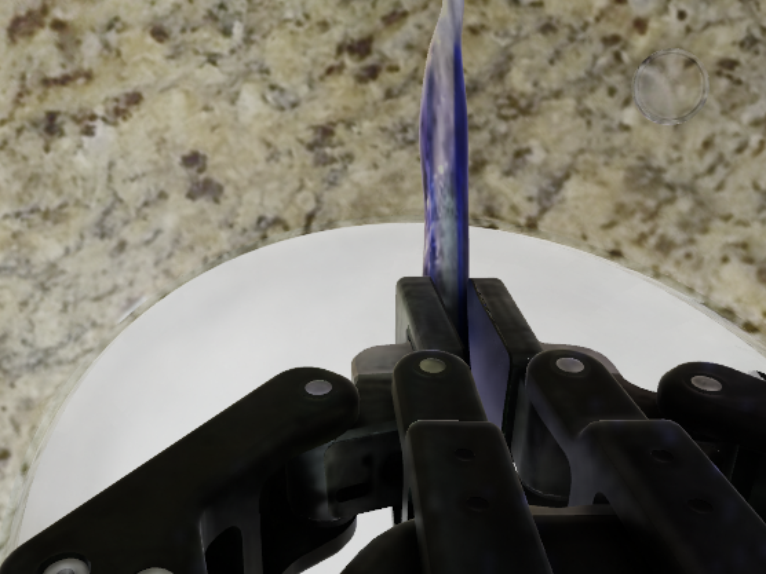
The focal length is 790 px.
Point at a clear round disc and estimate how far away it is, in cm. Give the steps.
Location: (661, 94)
Edges: (630, 86), (709, 86)
Apparent size = 709 - 630 = 79 px
True size ≈ 2.8 cm
Depth = focal length * true size / apparent size = 790 * 2.8 / 79 = 28.0 cm
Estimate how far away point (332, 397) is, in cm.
11.7
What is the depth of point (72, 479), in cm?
37.3
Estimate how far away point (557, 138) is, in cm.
28.6
